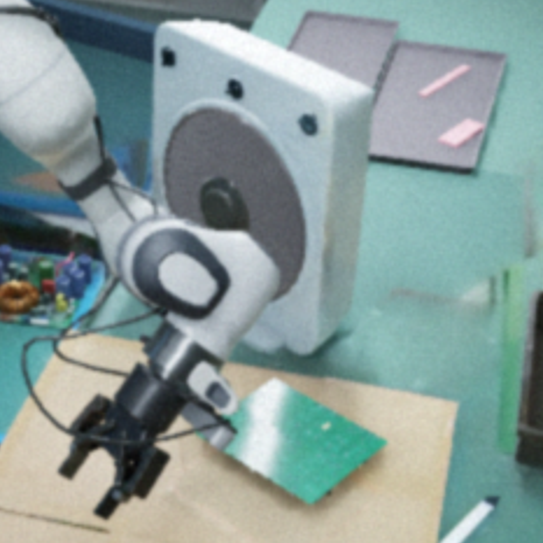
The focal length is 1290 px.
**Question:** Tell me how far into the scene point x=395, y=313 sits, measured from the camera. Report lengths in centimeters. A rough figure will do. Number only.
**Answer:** 213

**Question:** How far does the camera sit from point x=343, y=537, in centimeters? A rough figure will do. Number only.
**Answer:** 168

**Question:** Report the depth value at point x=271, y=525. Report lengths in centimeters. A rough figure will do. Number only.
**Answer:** 169

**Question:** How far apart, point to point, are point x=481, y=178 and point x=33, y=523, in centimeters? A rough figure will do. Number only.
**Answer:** 124

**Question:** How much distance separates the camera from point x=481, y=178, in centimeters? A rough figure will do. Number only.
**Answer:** 254

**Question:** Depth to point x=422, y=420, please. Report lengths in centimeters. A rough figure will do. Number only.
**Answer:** 189

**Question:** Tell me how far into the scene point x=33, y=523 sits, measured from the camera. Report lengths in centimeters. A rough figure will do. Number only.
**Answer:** 166

